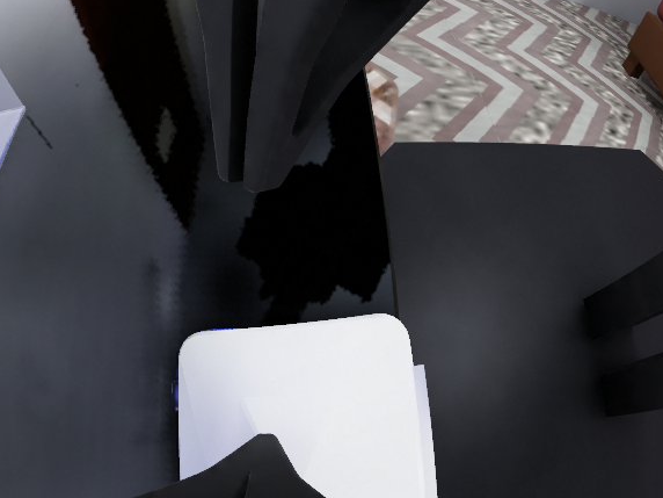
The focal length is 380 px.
hand move to the surface at x=305, y=348: 0.4 in to the right, 0.9 in up, 0.6 in forward
the surface at x=493, y=276 offset from gripper (L/R): 8.6 in to the right
remaining stroke from fingertips to the surface at x=650, y=300: 6.4 in
depth to the surface at x=493, y=276: 14.6 in
sideways offset of the surface at x=650, y=300 from fingertips: 13.6 in to the right
